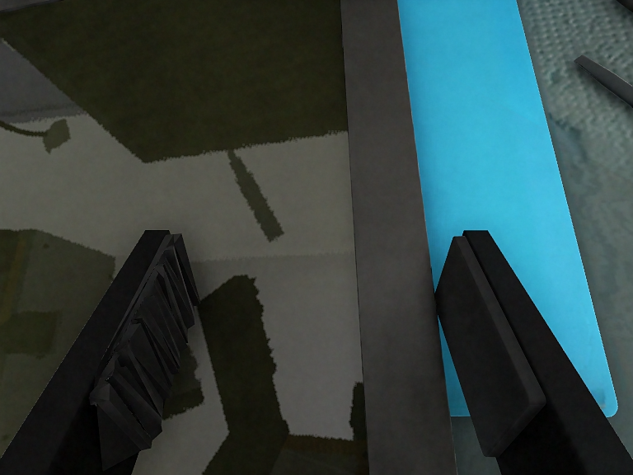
<question>What's the camera depth reading for the spot at <574, 393>? A rough figure will do.</question>
<answer>0.06 m.</answer>
<question>Is the camera more than 0.1 m away from the spot at <505, 339>?</question>
<answer>Nope.</answer>
<question>Guess how far the black screen panel at <405, 344> is from the lens. A rough figure will do.</question>
<answer>0.11 m.</answer>
<question>Of the spot at <543, 452> and the spot at <411, 396>, which is a longer way from the camera?</question>
<answer>The spot at <411, 396>.</answer>
